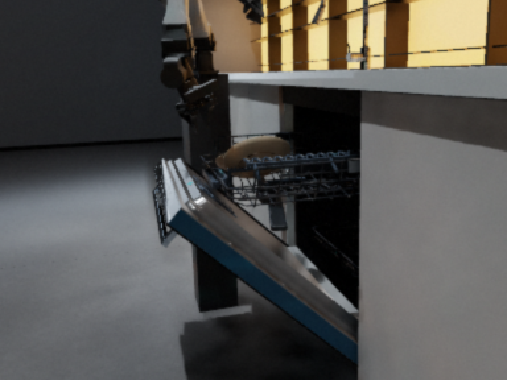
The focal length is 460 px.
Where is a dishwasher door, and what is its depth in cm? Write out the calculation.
Position in the image: (329, 318)
Edges: (155, 188), (357, 345)
Apparent span = sqrt((357 - 155)^2 + (345 - 188)^2) = 256 px
Real span ≈ 61.5 cm
Distance = focal length * real span / apparent span = 460 * 61.5 / 256 = 110.5 cm
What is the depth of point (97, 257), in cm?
217.0
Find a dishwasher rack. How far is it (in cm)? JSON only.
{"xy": [272, 190], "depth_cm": 125.3}
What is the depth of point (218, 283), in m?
1.650
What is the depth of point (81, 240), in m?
2.402
